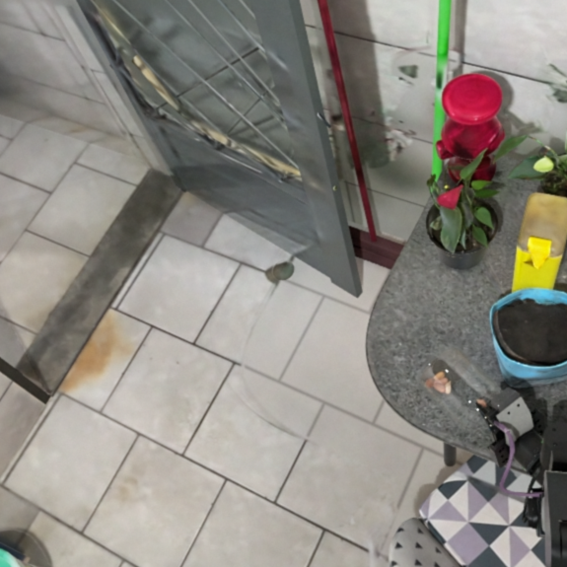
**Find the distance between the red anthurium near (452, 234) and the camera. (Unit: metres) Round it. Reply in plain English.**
1.3 m.

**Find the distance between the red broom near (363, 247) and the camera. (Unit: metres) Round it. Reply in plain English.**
2.4 m.

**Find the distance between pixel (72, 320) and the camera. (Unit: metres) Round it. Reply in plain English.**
2.5 m.

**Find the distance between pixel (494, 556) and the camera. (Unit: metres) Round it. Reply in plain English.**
1.5 m.

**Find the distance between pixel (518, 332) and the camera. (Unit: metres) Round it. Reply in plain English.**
1.3 m.

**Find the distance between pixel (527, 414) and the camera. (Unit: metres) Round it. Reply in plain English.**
1.2 m.

